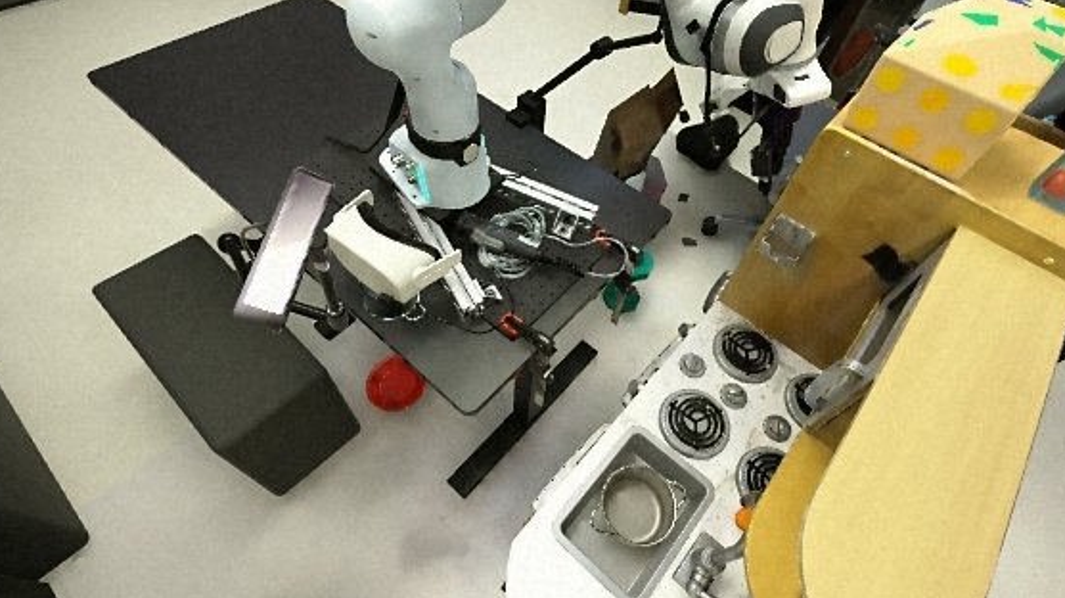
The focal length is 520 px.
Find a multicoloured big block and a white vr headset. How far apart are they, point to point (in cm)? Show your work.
Multicoloured big block: at (933, 106), depth ≈ 69.6 cm
White vr headset: at (395, 263), depth ≈ 76.1 cm
Difference across the image ≈ 77.2 cm
Depth difference = 76.1 - 69.6 = 6.5 cm
Straight-line distance = √(difference across the image² + depth difference²) = √(77.2² + 6.5²) = 77.5 cm
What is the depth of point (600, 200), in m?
1.086
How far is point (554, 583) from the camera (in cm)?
80.2
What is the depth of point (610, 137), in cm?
148.3
